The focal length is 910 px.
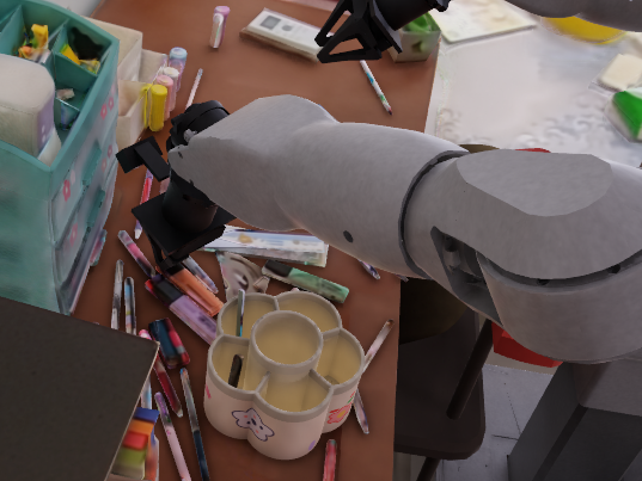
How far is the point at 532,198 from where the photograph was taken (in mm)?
531

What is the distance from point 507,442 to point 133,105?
870 mm

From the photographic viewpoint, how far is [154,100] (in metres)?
1.20

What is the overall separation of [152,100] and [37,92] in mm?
372

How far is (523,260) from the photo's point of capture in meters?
0.52

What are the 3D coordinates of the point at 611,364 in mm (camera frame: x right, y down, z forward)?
(364, 156, 1172)

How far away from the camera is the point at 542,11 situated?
1133 mm

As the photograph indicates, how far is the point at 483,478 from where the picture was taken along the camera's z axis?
5.058 feet

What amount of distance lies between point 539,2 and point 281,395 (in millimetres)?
581

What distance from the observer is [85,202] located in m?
0.97

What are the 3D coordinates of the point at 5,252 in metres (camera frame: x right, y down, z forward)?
(-0.321, 0.012, 0.916)

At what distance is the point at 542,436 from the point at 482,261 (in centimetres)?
94.1

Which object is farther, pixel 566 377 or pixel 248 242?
pixel 566 377

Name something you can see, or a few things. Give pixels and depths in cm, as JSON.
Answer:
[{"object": "cream flower-shaped pen holder", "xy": [301, 328], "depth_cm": 93.7}, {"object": "orange highlighter", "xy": [200, 289], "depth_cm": 103.9}, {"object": "thin dark blue pen", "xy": [190, 408], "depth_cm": 93.2}]

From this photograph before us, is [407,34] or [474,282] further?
[407,34]

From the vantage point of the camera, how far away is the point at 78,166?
0.93m

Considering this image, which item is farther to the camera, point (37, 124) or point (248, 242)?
point (248, 242)

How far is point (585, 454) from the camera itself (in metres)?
1.35
